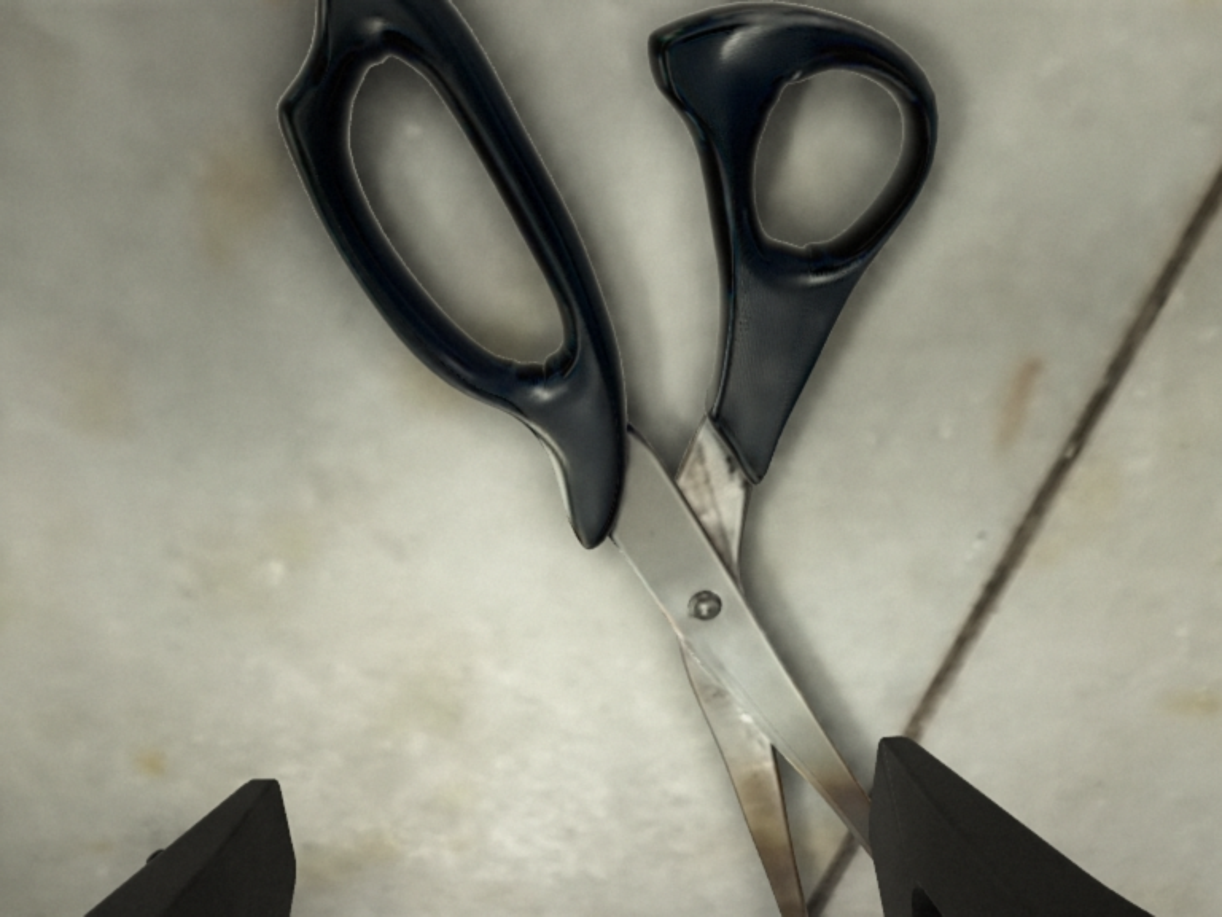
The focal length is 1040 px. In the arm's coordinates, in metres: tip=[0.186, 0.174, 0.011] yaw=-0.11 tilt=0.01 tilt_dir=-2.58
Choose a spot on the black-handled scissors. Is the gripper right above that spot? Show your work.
Black-handled scissors: at (719, 70)
Going straight down, the gripper lands at: (584, 507)
Gap right in the picture ≈ 0.020 m
Gap up in the picture ≈ 0.068 m
Picture right, in the arm's axes = (cos(yaw), sin(yaw)) = (cos(-0.11), sin(-0.11)) = (0.994, -0.110)
Picture up, in the arm's axes = (-sin(yaw), cos(yaw)) = (0.110, 0.994)
Move = gap right × picture right + gap up × picture up = 0.020 × (0.994, -0.110) + 0.068 × (0.110, 0.994) = (0.027, 0.065) m
Target = tip + move = (0.186, 0.174) + (0.027, 0.065) = (0.213, 0.239) m
Length of the move = √(0.027² + 0.065²) = 0.070 m
Lined up (within 0.02 m)? 0.070 ≥ 0.02, so no
